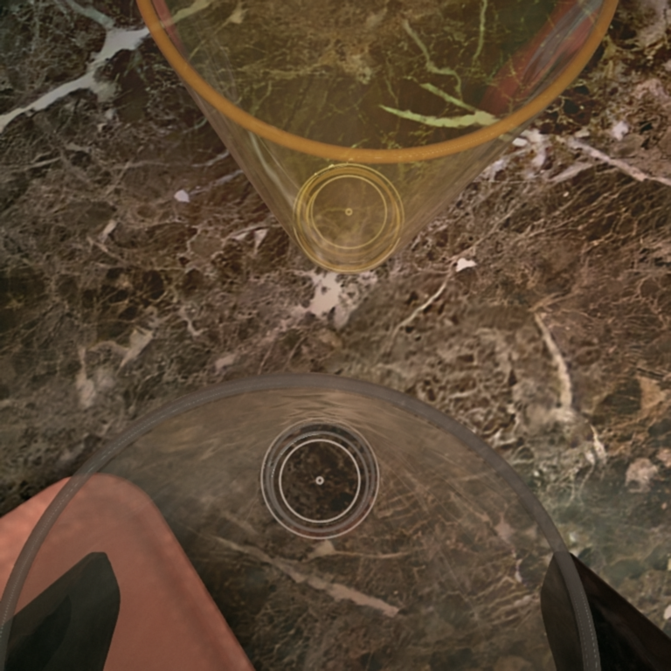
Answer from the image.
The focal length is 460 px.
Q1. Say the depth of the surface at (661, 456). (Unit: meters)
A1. 0.206 metres

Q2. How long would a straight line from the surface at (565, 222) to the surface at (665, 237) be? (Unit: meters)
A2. 0.047 metres

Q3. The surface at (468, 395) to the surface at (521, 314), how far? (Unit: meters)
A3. 0.044 metres

